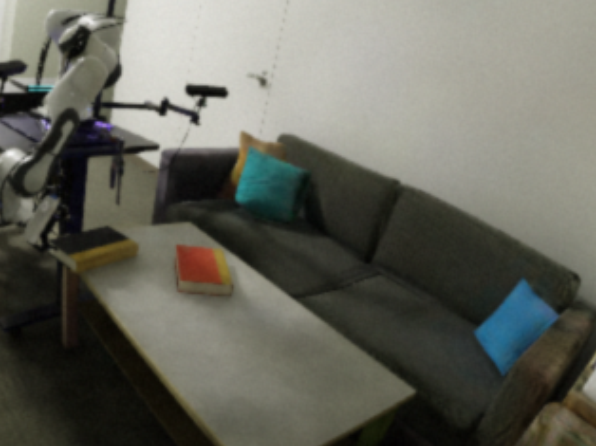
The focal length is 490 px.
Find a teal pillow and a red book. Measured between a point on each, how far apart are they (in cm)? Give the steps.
Teal pillow: at (259, 192), depth ≈ 207.4 cm
Red book: at (204, 270), depth ≈ 148.0 cm
Gap across the image ≈ 38.5 cm
Depth gap = 207.4 − 148.0 = 59.4 cm
Total distance = √(gap across the image² + depth gap²) = √(38.5² + 59.4²) = 70.8 cm
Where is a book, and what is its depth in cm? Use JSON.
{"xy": [74, 245], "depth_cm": 145.4}
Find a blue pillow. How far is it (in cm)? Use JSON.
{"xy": [505, 321], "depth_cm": 141.2}
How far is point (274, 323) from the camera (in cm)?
136.1
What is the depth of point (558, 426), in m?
0.825
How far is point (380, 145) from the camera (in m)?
2.167
